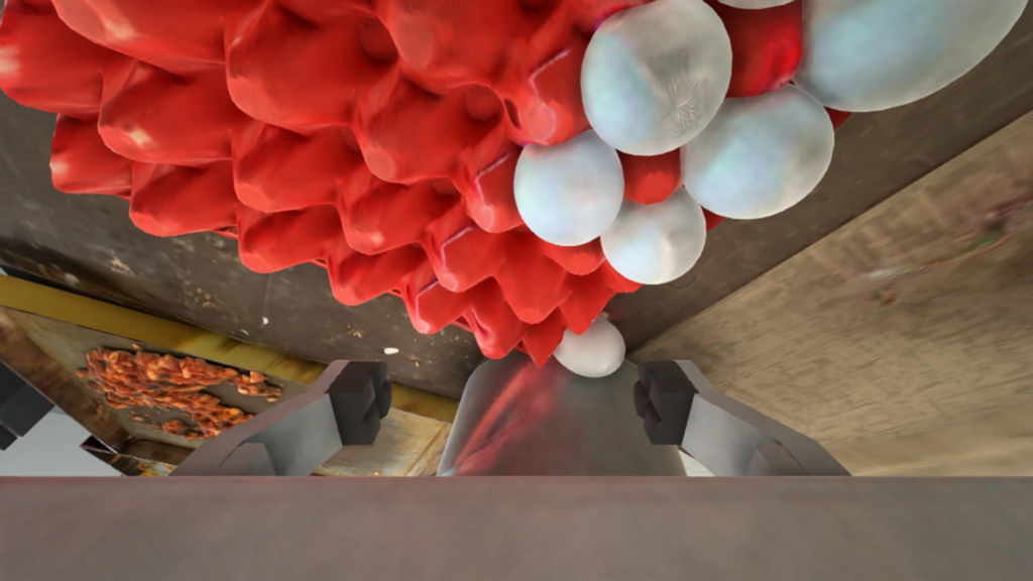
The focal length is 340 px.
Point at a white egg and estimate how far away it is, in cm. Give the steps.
Position in the image: (669, 94)
Endpoints: (581, 77), (730, 77)
Size in the image = 730 - 581 = 149 px
Actual size ≈ 4.2 cm
Depth = focal length · actual size / size in the image = 340 · 4.2 / 149 = 9.6 cm
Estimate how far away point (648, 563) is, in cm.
4.3
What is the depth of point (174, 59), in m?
0.126
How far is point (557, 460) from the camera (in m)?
0.210
